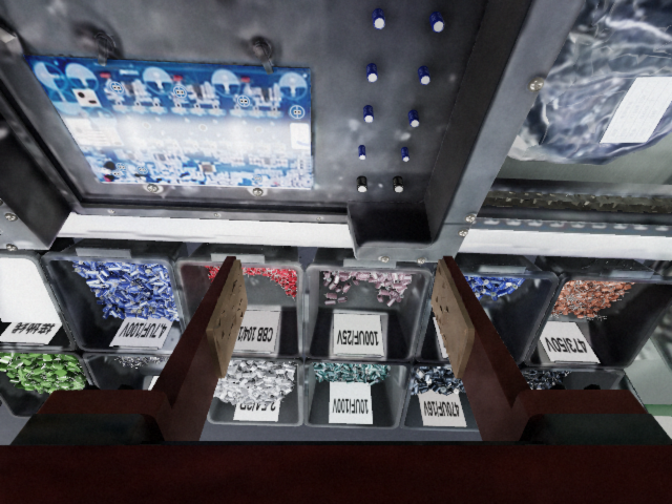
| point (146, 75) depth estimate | 219mm |
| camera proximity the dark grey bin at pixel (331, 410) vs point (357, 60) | point (357, 60) |
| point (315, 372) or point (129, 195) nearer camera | point (129, 195) |
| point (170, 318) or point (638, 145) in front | point (638, 145) |
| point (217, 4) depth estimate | 191mm |
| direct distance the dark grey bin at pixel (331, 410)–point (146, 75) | 418mm |
